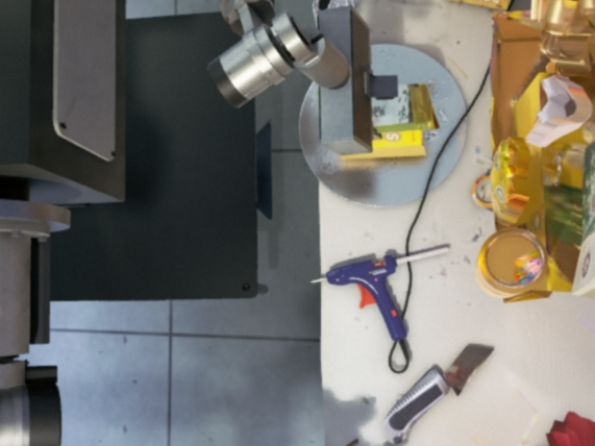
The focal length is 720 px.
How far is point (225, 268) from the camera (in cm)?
122.2
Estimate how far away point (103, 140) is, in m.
0.74
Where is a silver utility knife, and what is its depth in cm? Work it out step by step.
Location: (397, 420)
Endpoints: (386, 436), (441, 377)
Apparent size = √((441 - 386)² + (436 - 377)²) = 81 px
Physical size ≈ 11.6 cm
Depth = focal length × physical size / apparent size = 720 × 11.6 / 81 = 103.1 cm
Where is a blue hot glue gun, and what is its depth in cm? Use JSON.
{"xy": [351, 273], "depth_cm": 106.2}
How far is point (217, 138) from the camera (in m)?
1.24
